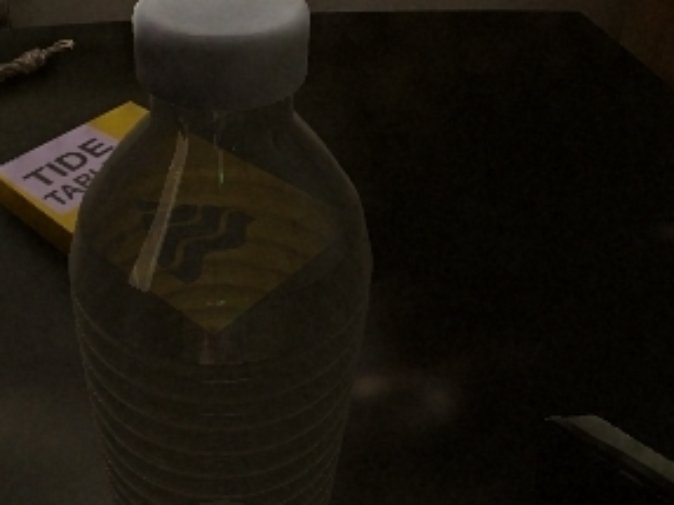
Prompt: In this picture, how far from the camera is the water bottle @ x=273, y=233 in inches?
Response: 4.9

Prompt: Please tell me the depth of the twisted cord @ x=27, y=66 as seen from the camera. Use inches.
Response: 19.6

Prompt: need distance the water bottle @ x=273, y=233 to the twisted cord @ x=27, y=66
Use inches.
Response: 17.7

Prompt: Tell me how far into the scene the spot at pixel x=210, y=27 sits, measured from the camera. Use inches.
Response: 4.3

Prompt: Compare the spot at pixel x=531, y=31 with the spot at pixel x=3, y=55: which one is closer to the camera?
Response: spot at pixel x=3, y=55

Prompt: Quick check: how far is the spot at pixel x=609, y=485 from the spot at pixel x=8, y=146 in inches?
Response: 17.2

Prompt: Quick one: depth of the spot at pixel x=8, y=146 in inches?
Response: 17.0

